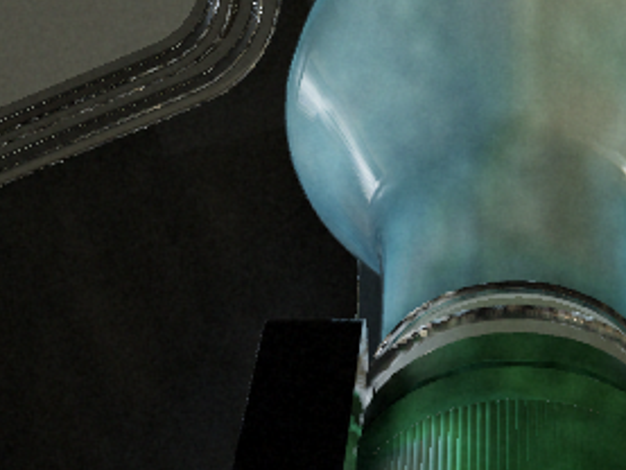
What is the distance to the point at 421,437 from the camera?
0.286 feet

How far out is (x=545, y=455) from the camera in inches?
3.24

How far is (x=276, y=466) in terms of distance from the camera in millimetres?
85

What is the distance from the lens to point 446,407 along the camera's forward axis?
0.088m

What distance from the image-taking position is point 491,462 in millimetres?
82

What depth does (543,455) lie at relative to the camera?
0.270 ft

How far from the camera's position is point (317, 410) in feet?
0.292

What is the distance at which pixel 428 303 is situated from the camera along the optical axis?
100 millimetres

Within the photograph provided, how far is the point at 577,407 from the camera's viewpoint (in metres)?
0.086
